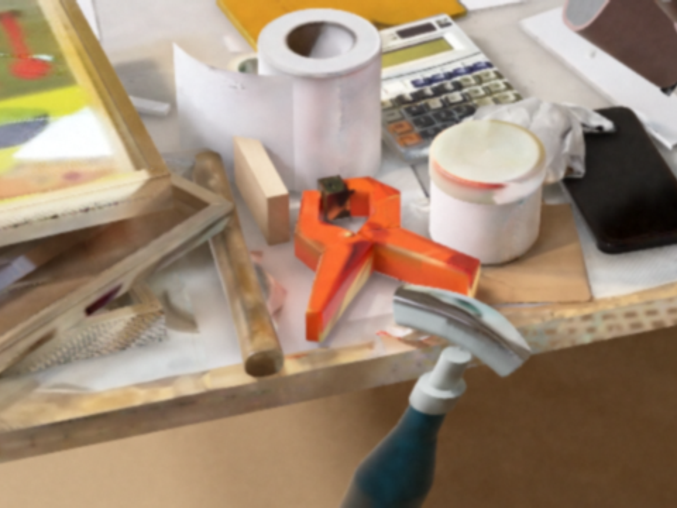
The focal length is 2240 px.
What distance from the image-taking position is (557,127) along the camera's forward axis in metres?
1.510

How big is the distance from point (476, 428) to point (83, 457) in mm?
403

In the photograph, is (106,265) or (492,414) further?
(492,414)

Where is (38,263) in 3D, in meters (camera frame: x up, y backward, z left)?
(-0.006, -1.386, 0.185)

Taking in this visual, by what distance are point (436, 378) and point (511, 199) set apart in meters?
0.131

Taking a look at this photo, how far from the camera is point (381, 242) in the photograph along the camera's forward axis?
143.2cm

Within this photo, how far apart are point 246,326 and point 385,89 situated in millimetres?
282

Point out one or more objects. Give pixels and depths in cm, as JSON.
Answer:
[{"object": "black smartphone", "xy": [633, 205], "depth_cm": 148.8}, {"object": "orange spring clamp", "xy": [347, 251], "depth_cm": 142.3}, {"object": "white round jar", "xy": [494, 230], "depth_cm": 143.1}, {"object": "white paper towel roll", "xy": [306, 81], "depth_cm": 146.1}, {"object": "brown cylindrical rod", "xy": [255, 325], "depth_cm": 137.3}]

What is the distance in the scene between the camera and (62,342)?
1.369 metres

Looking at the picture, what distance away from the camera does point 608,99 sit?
160.2 cm

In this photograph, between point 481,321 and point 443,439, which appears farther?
point 443,439

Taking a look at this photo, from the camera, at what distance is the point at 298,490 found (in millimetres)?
2241

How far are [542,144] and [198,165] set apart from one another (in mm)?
235

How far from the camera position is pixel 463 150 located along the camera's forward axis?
143.8cm

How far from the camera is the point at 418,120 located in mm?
1561

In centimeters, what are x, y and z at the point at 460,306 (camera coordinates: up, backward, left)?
(-3.2, -134.6, -7.3)

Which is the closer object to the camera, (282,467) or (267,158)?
(267,158)

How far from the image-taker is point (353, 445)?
90.25 inches
